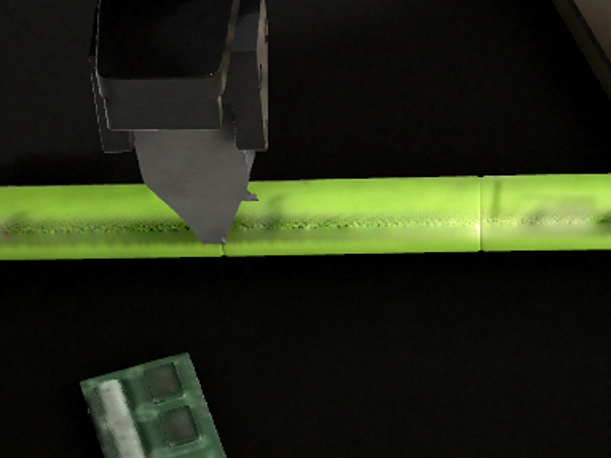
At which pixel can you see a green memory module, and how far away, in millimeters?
(176, 457), 659 millimeters

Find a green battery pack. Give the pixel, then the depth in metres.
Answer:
(43, 227), 0.686 metres

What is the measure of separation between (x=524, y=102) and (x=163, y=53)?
0.660 feet

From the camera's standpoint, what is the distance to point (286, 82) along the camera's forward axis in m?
0.751

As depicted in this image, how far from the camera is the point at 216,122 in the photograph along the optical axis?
562 millimetres

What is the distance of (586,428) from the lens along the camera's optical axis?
0.660 meters

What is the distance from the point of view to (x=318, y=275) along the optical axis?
27.58 inches

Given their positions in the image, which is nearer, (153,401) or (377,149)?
(153,401)

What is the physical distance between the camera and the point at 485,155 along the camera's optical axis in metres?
0.726

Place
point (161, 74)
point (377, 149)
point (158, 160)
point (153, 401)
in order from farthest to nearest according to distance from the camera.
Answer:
1. point (377, 149)
2. point (153, 401)
3. point (158, 160)
4. point (161, 74)

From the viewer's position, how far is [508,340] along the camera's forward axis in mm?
681

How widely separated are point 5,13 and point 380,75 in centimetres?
11.3

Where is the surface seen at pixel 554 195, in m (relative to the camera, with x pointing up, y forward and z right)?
(0.008, 0.673, 0.062)

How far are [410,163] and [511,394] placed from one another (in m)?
0.085

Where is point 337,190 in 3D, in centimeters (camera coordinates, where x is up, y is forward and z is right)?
(1.0, 68.1, 0.8)

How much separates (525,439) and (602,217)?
0.195ft

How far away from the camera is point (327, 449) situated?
0.661 meters

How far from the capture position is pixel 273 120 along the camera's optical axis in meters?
0.741

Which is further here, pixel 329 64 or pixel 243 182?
pixel 329 64
